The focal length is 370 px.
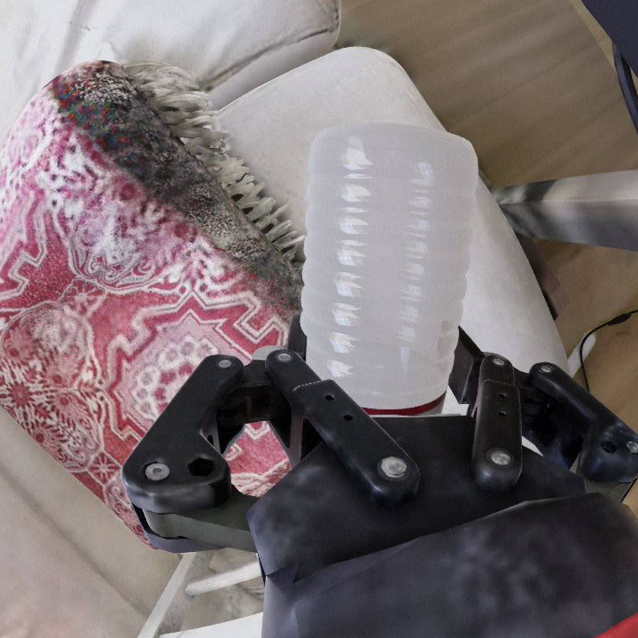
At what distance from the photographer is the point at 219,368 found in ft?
0.361

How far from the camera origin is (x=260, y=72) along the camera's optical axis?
391mm

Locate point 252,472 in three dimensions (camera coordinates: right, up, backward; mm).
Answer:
(-61, -146, -327)

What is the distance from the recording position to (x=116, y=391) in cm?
31.0

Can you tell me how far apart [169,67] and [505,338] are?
40.5cm

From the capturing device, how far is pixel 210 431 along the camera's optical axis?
0.093 m

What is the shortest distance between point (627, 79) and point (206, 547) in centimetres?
27.9

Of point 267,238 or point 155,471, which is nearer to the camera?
point 155,471

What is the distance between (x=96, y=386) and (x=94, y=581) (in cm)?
28.3

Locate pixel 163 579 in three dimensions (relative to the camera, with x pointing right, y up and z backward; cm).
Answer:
(-23.1, -40.8, -43.8)

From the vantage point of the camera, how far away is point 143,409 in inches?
12.10

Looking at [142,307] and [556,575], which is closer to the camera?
[556,575]

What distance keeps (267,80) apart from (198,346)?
1.216 ft

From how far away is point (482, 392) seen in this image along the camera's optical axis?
100 millimetres

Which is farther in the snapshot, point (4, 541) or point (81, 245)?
point (4, 541)

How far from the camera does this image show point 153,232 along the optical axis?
0.830 ft

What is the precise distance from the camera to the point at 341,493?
2.82 inches
